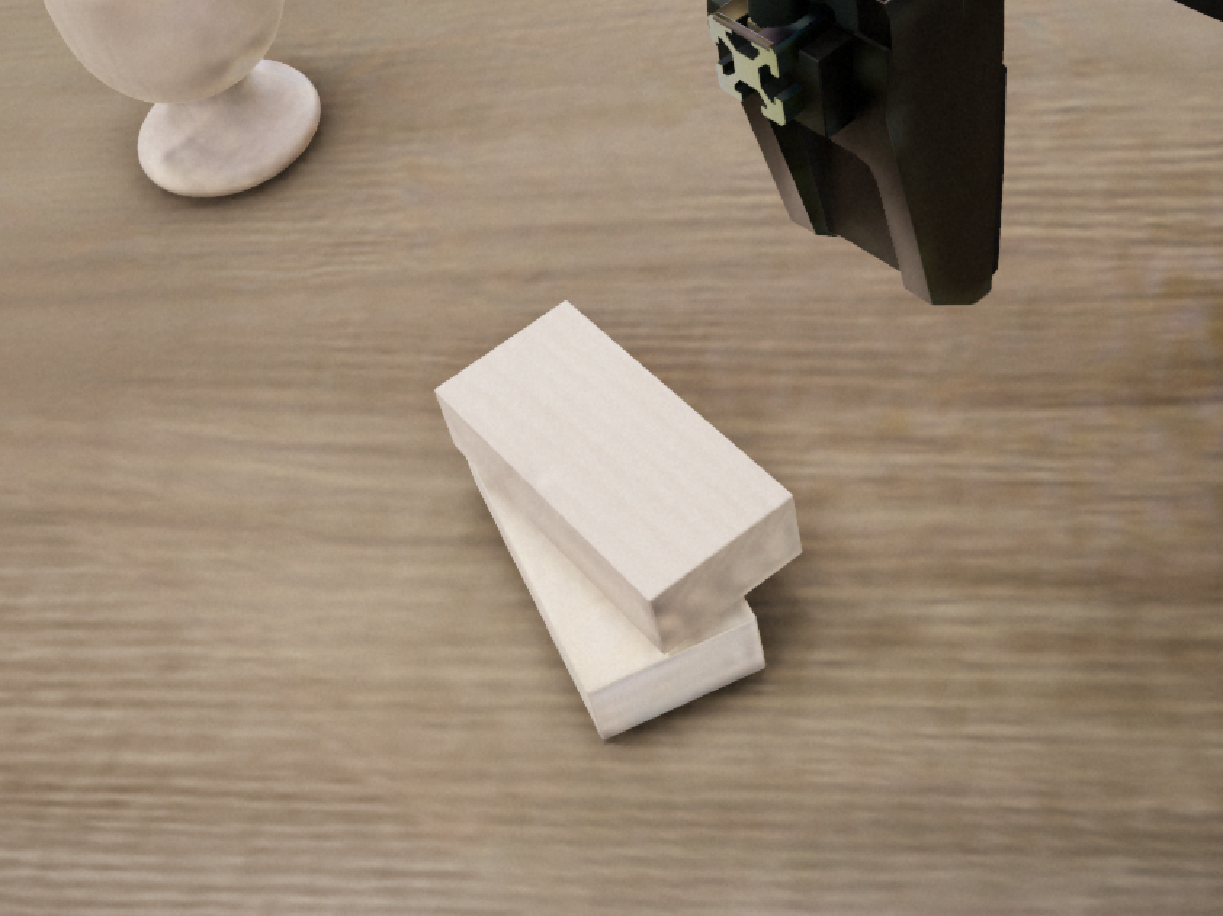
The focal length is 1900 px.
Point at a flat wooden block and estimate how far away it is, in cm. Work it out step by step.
Pixel: (583, 407)
Edges: (549, 540), (685, 403)
Size in the image = sqrt((685 - 549)**2 + (540 - 403)**2) = 193 px
Real size ~ 3.1 cm
Depth = focal length * real size / size in the image = 1900 * 3.1 / 193 = 30.5 cm
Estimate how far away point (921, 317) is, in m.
0.345
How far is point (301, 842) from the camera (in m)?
0.305
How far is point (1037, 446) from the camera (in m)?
0.321
